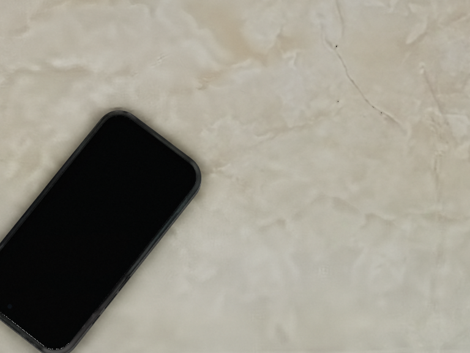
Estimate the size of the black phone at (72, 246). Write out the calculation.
Actual size ≈ 14.5 cm
Opposite edges: (13, 322), (159, 139)
Size in pixels = √((159 - 13)² + (322 - 139)²) = 234 px
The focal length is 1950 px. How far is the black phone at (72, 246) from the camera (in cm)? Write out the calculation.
Depth = focal length × actual size / size in pixels = 1950 × 14.5 / 234 = 120.8 cm
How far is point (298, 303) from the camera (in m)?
1.20
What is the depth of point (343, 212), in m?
1.22
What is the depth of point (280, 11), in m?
1.25
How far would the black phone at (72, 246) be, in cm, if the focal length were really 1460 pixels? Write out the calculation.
Depth = focal length × actual size / size in pixels = 1460 × 14.5 / 234 = 90.5 cm
